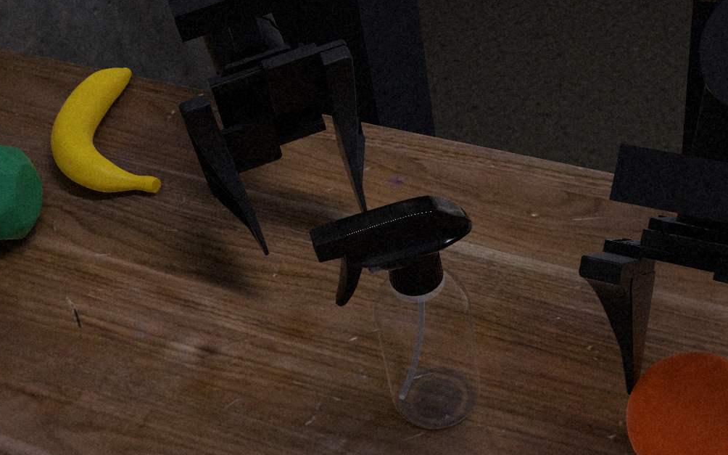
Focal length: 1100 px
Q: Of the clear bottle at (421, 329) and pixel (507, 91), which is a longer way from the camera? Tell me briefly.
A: That's pixel (507, 91).
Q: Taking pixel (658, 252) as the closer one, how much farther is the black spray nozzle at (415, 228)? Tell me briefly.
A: I'd say 0.093 metres.
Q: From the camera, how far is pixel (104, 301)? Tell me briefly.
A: Close to 0.856 metres.
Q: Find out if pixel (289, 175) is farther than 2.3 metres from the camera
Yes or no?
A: no
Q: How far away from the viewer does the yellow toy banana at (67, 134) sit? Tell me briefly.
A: It's about 0.952 metres away.
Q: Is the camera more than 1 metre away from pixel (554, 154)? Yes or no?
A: yes
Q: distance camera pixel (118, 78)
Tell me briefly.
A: Pixel (118, 78) sits about 1.025 metres away.
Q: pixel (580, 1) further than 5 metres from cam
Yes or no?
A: no
